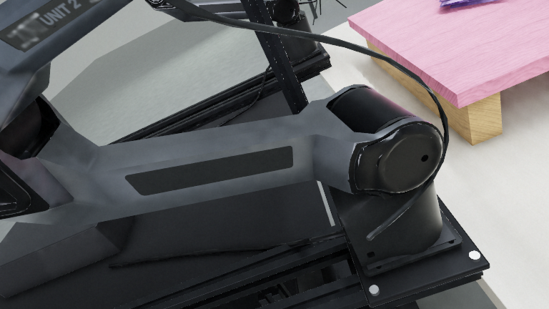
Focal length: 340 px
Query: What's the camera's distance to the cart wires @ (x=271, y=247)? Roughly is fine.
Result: 0.45 metres
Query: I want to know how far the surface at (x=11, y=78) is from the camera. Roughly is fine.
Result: 0.18 metres
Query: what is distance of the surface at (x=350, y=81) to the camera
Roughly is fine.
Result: 0.73 metres
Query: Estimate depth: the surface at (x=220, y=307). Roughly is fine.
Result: 0.70 metres
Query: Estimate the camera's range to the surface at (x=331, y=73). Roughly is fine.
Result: 0.80 metres
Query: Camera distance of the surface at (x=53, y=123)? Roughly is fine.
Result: 0.26 metres
